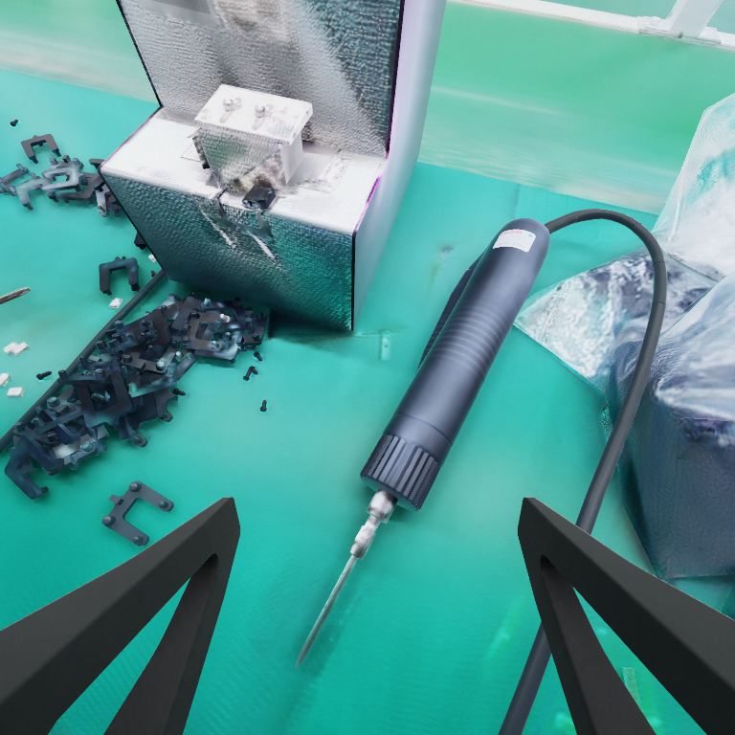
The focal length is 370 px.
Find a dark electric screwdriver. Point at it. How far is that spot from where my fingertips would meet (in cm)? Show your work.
Where the fingertips would meet: pixel (376, 513), depth ≈ 10.7 cm
Dark electric screwdriver: pixel (496, 300), depth ≈ 20.1 cm
Forward = object depth - fingertip depth = 20.1 - 10.7 = 9.4 cm
Right of the fingertips ≈ 6.8 cm
Down from the fingertips ≈ -8.0 cm
Total distance = √(forward² + right² + down²) = √(9.4² + 6.8² + (-8.0)²) = 14.1 cm
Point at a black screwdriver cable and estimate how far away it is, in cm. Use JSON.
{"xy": [610, 453], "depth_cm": 15.3}
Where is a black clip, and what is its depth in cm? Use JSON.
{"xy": [107, 271], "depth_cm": 23.4}
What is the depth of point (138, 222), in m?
0.192
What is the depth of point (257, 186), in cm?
16.4
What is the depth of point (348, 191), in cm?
16.8
